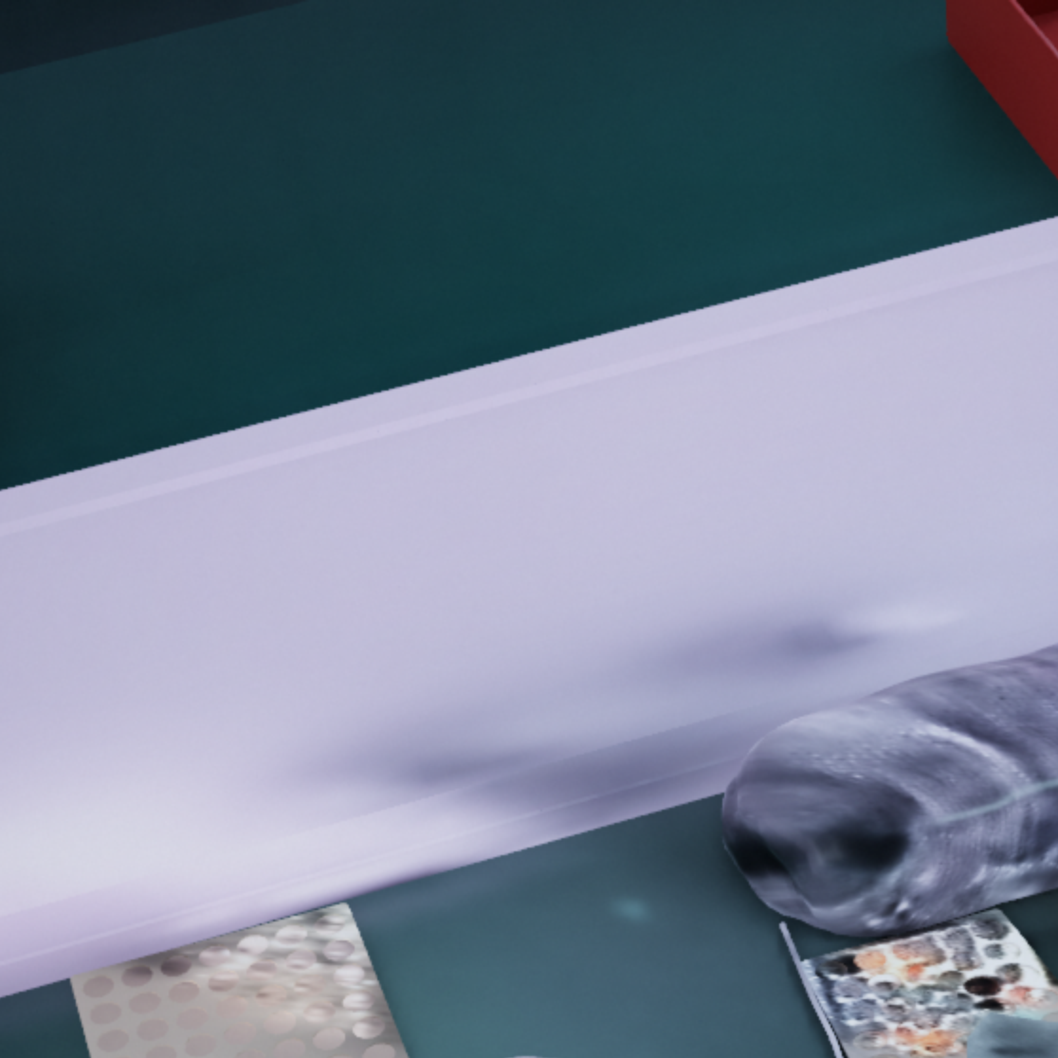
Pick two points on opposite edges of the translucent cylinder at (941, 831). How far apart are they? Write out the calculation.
Physical size ~ 16.8 cm
Edge pixels: (898, 682), (966, 915)
Size in the image = sqrt((966 - 898)**2 + (915 - 682)**2) = 243 px
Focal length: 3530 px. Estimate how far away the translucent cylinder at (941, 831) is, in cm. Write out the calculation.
Depth = focal length * physical size / size in the image = 3530 * 16.8 / 243 = 244.0 cm
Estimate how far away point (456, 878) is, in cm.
243.5
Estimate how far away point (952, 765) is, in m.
2.346
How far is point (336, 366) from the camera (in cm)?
292.5
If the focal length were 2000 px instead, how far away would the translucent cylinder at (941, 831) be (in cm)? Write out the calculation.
Depth = focal length * physical size / size in the image = 2000 * 16.8 / 243 = 138.3 cm
